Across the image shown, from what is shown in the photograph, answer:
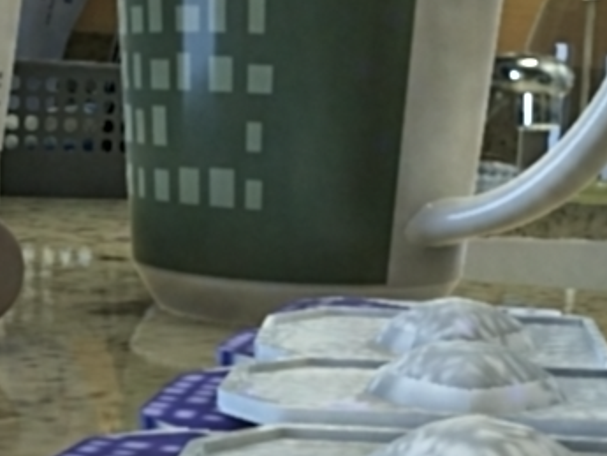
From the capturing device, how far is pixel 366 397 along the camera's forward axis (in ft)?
0.40

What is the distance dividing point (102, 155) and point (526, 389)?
1.428 feet

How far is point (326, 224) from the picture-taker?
23.0 centimetres

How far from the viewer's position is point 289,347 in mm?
149

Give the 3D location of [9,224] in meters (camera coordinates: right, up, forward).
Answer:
(-0.101, 0.001, 0.417)

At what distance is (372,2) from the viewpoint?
0.736 feet

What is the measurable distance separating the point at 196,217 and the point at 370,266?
3.5 cm

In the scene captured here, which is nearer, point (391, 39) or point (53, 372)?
point (53, 372)

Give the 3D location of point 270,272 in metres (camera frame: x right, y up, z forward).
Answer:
(-0.006, -0.008, 0.232)

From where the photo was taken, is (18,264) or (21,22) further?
(21,22)

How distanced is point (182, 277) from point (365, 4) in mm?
65

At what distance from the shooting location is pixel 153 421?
0.428 ft

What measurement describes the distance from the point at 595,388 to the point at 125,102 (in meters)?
0.15

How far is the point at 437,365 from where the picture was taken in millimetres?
120

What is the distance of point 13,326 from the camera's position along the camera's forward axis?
228mm

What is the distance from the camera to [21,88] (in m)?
0.52

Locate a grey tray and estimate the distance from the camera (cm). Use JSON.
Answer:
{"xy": [50, 178], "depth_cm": 53.3}
